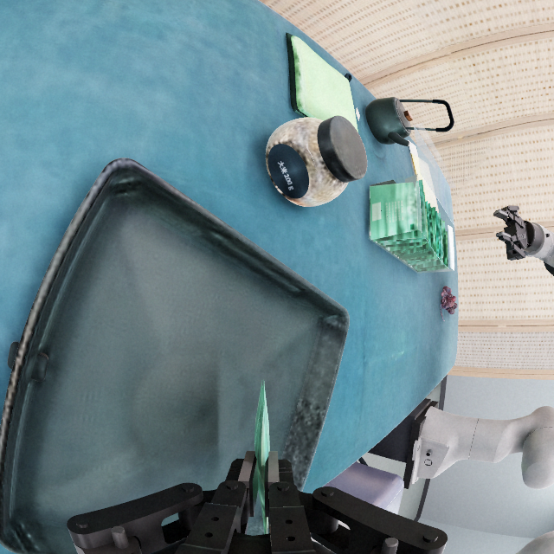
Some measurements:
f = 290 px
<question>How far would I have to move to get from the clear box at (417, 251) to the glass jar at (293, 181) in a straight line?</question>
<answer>267 millimetres</answer>
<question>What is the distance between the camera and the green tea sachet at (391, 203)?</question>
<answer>399 millimetres</answer>
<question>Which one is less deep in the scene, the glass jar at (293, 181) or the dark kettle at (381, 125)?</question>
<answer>the glass jar</answer>
